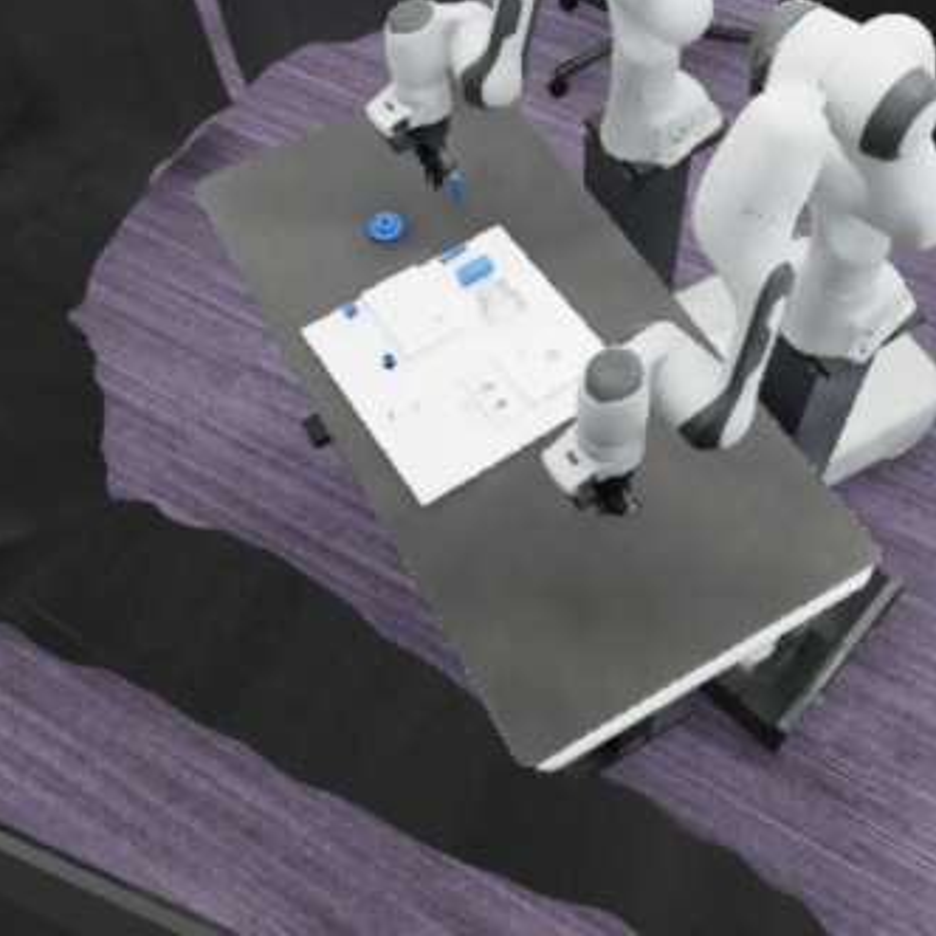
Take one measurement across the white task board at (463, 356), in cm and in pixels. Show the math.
Real span ≈ 38.2 cm
Edges: (362, 419), (560, 297)
Span in pixels = √((560 - 362)² + (419 - 297)²) = 233 px
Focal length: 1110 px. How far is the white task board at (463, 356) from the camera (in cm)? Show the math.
Distance from the camera = focal length × real span / span in pixels = 1110 × 38.2 / 233 = 182.0 cm
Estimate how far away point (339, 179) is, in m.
1.975
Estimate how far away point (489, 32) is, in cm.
155.8
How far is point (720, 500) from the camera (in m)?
1.624
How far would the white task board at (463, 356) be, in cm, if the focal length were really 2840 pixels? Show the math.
Distance from the camera = focal length × real span / span in pixels = 2840 × 38.2 / 233 = 465.6 cm
